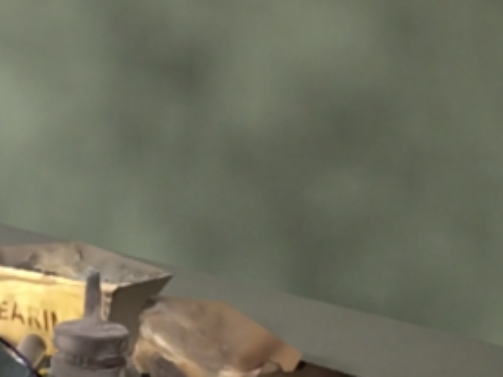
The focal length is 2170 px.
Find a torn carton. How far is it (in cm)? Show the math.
Position in the image: (183, 339)
Opposite edges: (137, 338), (294, 368)
Size in the image = sqrt((294 - 137)**2 + (368 - 338)**2) = 160 px
Real size ~ 28.8 cm
Depth = focal length * real size / size in the image = 2170 * 28.8 / 160 = 390.6 cm
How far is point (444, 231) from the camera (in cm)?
426.7
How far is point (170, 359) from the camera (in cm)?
379.6
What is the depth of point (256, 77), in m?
4.50
